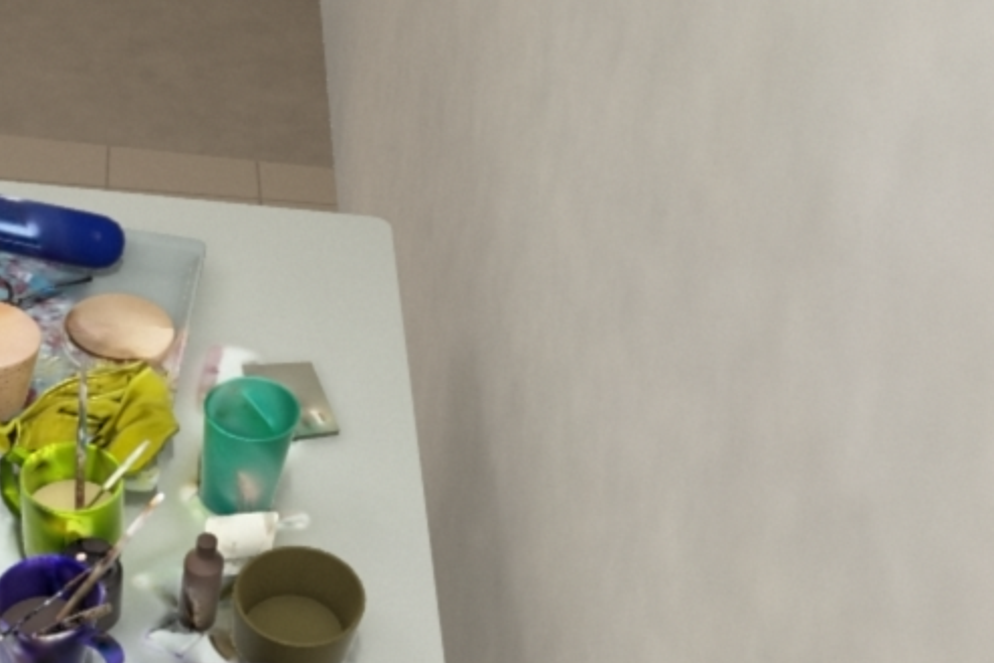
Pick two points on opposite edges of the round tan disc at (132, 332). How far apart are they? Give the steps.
Actual span ≈ 10.9 cm
Edge pixels: (62, 332), (173, 332)
Apparent span = 173 - 62 = 111 px
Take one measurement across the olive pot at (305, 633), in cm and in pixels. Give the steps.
Actual span ≈ 11.2 cm
Edge pixels: (234, 586), (356, 635)
Apparent span = √((356 - 234)² + (635 - 586)²) = 131 px
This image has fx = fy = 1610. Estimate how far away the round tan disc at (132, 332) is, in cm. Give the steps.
Depth = focal length · actual span / apparent span = 1610 · 10.9 / 111 = 158.1 cm
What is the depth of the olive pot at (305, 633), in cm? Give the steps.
Depth = focal length · actual span / apparent span = 1610 · 11.2 / 131 = 137.6 cm
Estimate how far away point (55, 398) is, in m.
1.539
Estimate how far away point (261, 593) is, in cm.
142.8
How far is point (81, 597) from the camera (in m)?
1.295
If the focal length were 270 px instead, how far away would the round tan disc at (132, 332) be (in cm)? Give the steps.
Depth = focal length · actual span / apparent span = 270 · 10.9 / 111 = 26.5 cm
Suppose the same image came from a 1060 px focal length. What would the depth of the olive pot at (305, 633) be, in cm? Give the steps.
Depth = focal length · actual span / apparent span = 1060 · 11.2 / 131 = 90.6 cm
